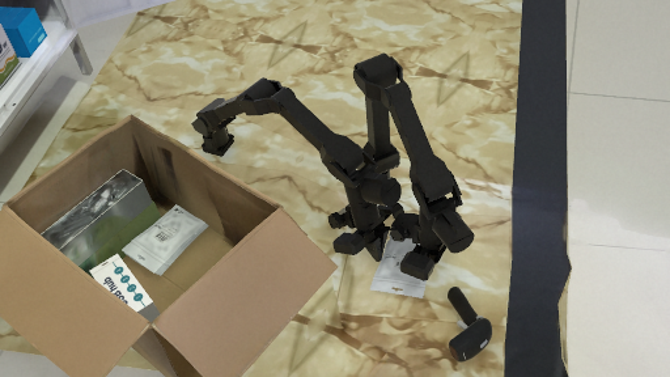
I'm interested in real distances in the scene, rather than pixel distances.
Find the distance between the spot at x=124, y=136 and the spot at x=458, y=241.
Going straight from the spot at x=124, y=136 to the spot at x=458, y=241 covers 2.5 feet.
Give me the depth of the spot at x=319, y=274.
The spot at x=319, y=274 is at a depth of 4.5 feet.
If you measured from the camera, would the spot at x=427, y=257 or the spot at x=115, y=1 be closer?
From the camera's viewpoint, the closer of the spot at x=427, y=257 and the spot at x=115, y=1 is the spot at x=427, y=257.
Tell me how far into the scene the long box seen at x=88, y=217 sits, measured from the camera.
Looking through the camera, the long box seen at x=88, y=217 is about 5.1 feet away.
please estimate depth for the black handheld scanner seen at x=461, y=343
The distance between the camera and the black handheld scanner seen at x=461, y=343 comes out to 4.6 feet.
Are the camera and the spot at x=118, y=246 less than 7 feet apart? Answer yes or no.
yes
Judging from the image, how far is the black handheld scanner seen at x=461, y=343 from the long box seen at x=88, y=217?
As the crow flies, the black handheld scanner seen at x=461, y=343 to the long box seen at x=88, y=217 is 2.7 feet.
What distance is the spot at x=71, y=200 from the camera at?
Seen from the camera, the spot at x=71, y=200 lies at a depth of 5.2 feet.
